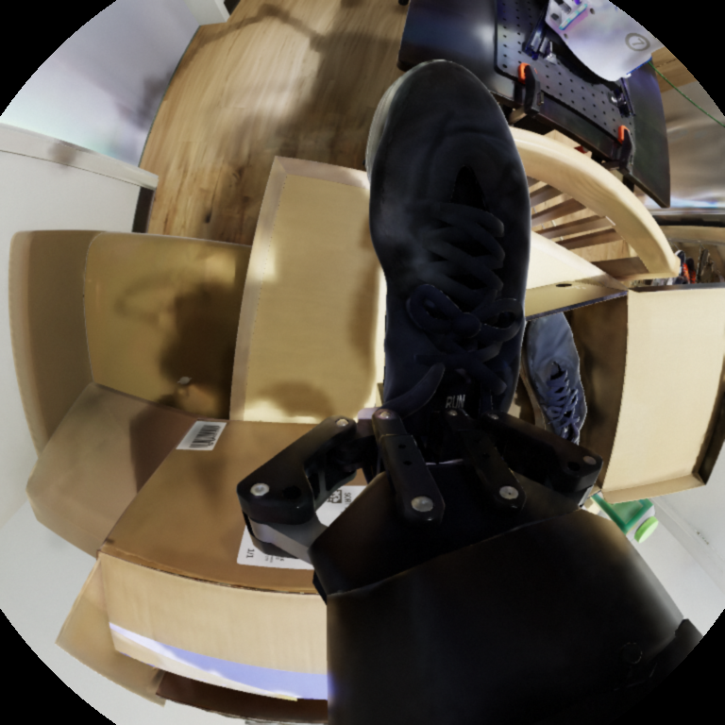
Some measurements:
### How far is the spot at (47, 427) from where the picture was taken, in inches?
around 19.4 in

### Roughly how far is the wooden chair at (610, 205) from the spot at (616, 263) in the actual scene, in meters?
around 0.203 m

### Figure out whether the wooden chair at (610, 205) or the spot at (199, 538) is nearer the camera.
the spot at (199, 538)

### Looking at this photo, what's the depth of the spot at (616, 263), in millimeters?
around 403 mm

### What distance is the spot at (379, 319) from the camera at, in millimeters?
around 379 mm

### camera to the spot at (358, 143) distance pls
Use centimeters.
around 93.8 cm

